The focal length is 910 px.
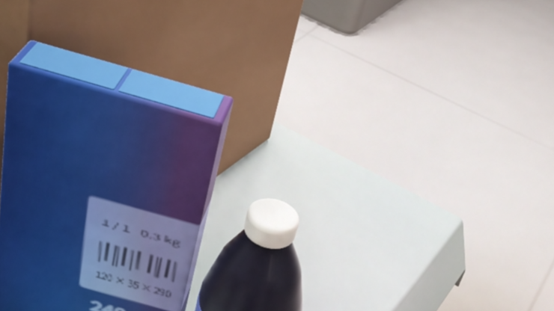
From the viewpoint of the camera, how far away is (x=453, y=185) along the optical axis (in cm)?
195.2

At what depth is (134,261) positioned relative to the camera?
615 millimetres

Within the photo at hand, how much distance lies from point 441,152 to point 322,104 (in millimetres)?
294

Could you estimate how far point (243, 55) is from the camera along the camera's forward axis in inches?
34.81

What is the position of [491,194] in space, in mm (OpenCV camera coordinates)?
(460, 83, 1957)

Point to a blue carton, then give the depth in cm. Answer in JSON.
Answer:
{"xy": [126, 175], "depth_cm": 57.4}

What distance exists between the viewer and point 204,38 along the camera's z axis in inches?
31.49

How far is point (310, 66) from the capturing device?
88.17 inches

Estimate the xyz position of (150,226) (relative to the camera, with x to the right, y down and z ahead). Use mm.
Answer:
(-83, 47, 595)

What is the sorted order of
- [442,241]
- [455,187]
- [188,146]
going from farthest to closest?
1. [455,187]
2. [442,241]
3. [188,146]

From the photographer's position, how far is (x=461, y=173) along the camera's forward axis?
2.00m

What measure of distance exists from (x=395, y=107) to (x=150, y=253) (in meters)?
1.61

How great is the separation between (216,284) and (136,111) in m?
0.13

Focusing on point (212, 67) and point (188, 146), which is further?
point (212, 67)

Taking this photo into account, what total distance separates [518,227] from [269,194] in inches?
41.22

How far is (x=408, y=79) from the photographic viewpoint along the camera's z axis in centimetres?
229.0

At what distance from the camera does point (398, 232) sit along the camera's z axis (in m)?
0.96

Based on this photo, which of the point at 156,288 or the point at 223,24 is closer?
the point at 156,288
